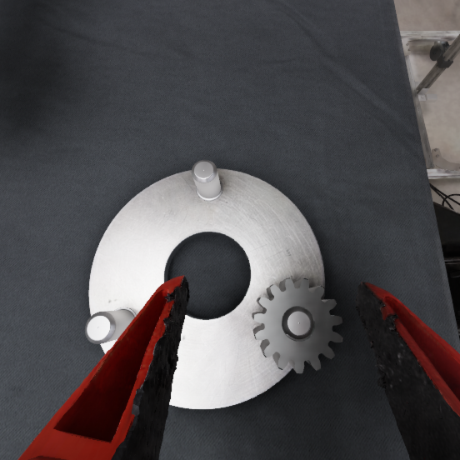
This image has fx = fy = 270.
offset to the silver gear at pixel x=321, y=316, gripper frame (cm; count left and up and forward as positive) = [-2.4, -2.5, 1.7]
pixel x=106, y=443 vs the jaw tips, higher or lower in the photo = lower
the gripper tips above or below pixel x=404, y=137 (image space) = below
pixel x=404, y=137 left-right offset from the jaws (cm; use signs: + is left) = -9.9
